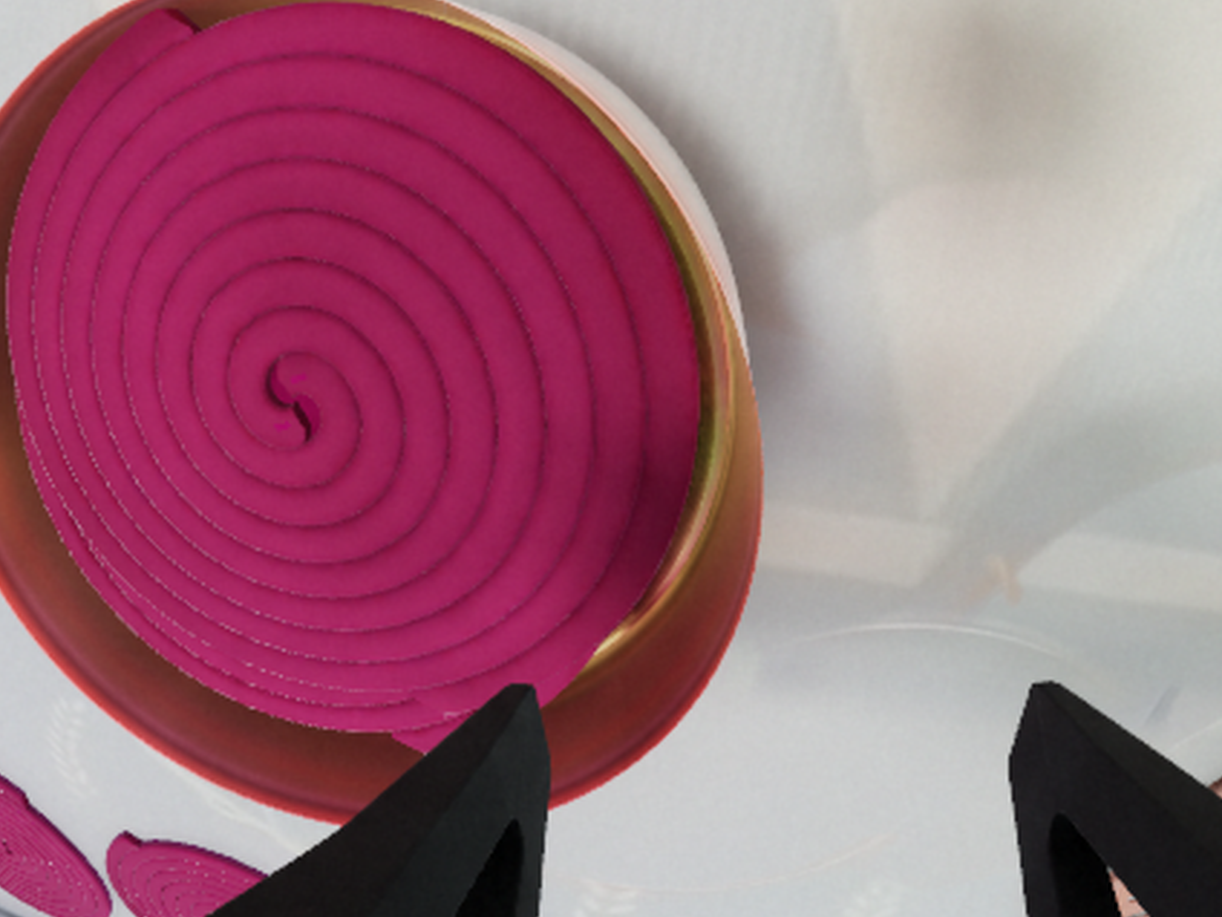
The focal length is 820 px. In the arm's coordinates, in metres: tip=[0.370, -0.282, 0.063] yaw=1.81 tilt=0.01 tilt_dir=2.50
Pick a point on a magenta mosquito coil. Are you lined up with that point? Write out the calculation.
Magenta mosquito coil: at (217, 269)
Where the gripper would land: (758, 412)
Offset right in the image: about -0.081 m
Offset up in the image: about 0.047 m
Image right, in the arm's axes = (cos(yaw), sin(yaw)) = (cos(1.81), sin(1.81)) = (-0.237, 0.972)
Image up, in the arm's axes = (-sin(yaw), cos(yaw)) = (-0.972, -0.237)
Move = offset right * image right + offset up * image up = -0.081 * (-0.237, 0.972) + 0.047 * (-0.972, -0.237) = (-0.026, -0.090) m
Target = tip + move = (0.370, -0.282) + (-0.026, -0.090) = (0.344, -0.372) m
Distance to move = sqrt((-0.026)^2 + (-0.090)^2) = 0.094 m
Lined up (within 0.02 m)? 0.094 >= 0.02, so no
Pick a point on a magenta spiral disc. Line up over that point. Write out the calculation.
Magenta spiral disc: at (36, 855)
Where the gripper would land: (758, 412)
Offset right in the image: about -0.329 m
Offset up in the image: about -0.191 m
Image right, in the arm's axes = (cos(yaw), sin(yaw)) = (cos(1.81), sin(1.81)) = (-0.237, 0.972)
Image up, in the arm's axes = (-sin(yaw), cos(yaw)) = (-0.972, -0.237)
Move = offset right * image right + offset up * image up = -0.329 * (-0.237, 0.972) + (-0.191) * (-0.972, -0.237) = (0.264, -0.275) m
Target = tip + move = (0.370, -0.282) + (0.264, -0.275) = (0.634, -0.557) m
Distance to move = sqrt(0.264^2 + (-0.275)^2) = 0.381 m
Lined up before moving (within 0.02 m)? 0.381 >= 0.02, so no
